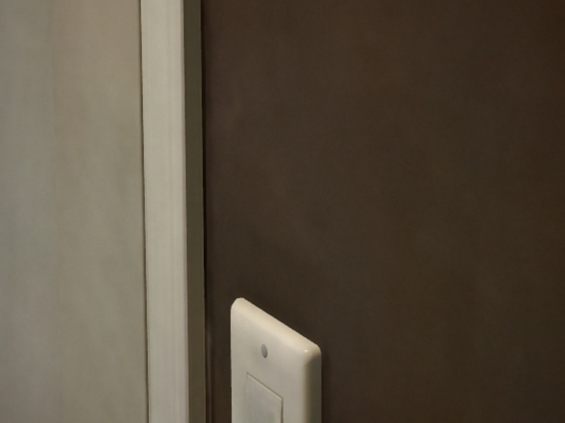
Need depth of the point at (138, 420) from the camera.
[a] 106.2 centimeters
[b] 194.4 centimeters
a
is the camera less than 52 centimeters away from the point at (281, 38)
[a] Yes
[b] No
b
How far is the point at (220, 164) from where the picture was taken?
[a] 93.7 centimeters
[b] 22.7 centimeters
[c] 46.2 centimeters
[d] 190.1 centimeters
a
Depth to the point at (454, 43), please.
[a] 76.1 centimeters
[b] 22.4 centimeters
[c] 41.3 centimeters
a
Guess how far the point at (430, 107) is from the lens.
[a] 48.6 centimeters
[b] 78.1 centimeters
[c] 30.2 centimeters
[d] 18.8 centimeters
b
is the camera less than 200 centimeters away from the point at (66, 297)
[a] Yes
[b] No
a
Guess how far the point at (120, 31) is from the lens.
[a] 52.0 centimeters
[b] 101.7 centimeters
[c] 26.6 centimeters
b
